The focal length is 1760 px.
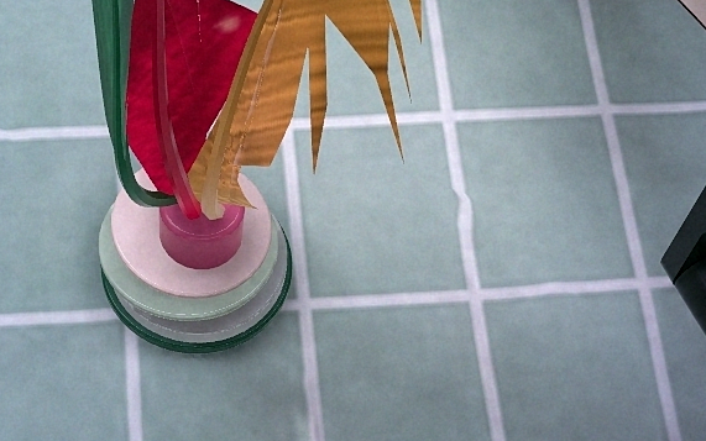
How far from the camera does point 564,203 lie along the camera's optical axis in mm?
406

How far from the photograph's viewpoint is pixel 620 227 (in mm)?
404

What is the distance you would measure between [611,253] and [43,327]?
0.421 ft

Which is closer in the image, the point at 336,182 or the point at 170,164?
the point at 170,164

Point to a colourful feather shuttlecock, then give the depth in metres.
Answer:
(157, 262), 0.370 metres

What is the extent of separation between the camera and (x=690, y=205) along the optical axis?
40.9 cm

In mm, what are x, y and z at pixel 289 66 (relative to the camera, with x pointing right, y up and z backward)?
(-9, 23, -260)

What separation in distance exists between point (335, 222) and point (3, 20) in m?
0.095

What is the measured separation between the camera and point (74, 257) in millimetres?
389

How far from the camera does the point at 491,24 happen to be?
43.0 centimetres

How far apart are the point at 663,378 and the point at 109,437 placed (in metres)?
0.121

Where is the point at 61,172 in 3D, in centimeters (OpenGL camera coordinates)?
(-6.6, 1.1, -39.9)

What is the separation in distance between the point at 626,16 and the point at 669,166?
44 millimetres

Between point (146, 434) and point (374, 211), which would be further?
point (374, 211)

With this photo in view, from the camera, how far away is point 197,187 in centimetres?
31.2

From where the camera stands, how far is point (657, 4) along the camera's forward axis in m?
0.438

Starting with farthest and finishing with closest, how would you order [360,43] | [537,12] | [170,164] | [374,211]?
[537,12]
[374,211]
[170,164]
[360,43]

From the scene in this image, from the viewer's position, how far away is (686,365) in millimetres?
388
